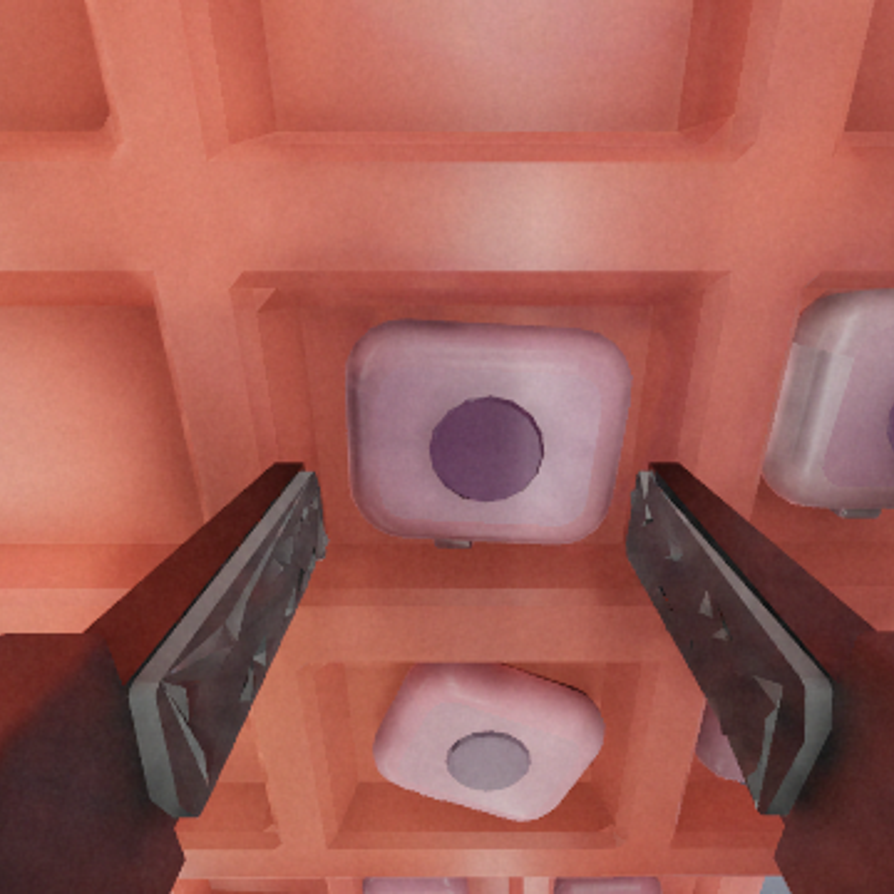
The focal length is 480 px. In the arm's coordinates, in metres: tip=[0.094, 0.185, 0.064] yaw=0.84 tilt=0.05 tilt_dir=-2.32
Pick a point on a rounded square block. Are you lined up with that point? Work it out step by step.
Rounded square block: pixel (423, 468)
Spot straight below the gripper: (477, 496)
Error right in the picture ≈ -0.009 m
Error up in the picture ≈ 0.005 m
Picture right, in the arm's axes = (cos(yaw), sin(yaw)) = (cos(0.84), sin(0.84)) = (0.667, 0.745)
Picture up, in the arm's axes = (-sin(yaw), cos(yaw)) = (-0.745, 0.667)
Move = error right × picture right + error up × picture up = -0.009 × (0.667, 0.745) + 0.005 × (-0.745, 0.667) = (-0.010, -0.003) m
Goal = tip + move = (0.094, 0.185) + (-0.010, -0.003) = (0.084, 0.182) m
Length of the move = √((-0.010)² + (-0.003)²) = 0.010 m
Lined up (within 0.02 m)? 0.010 < 0.02, so yes
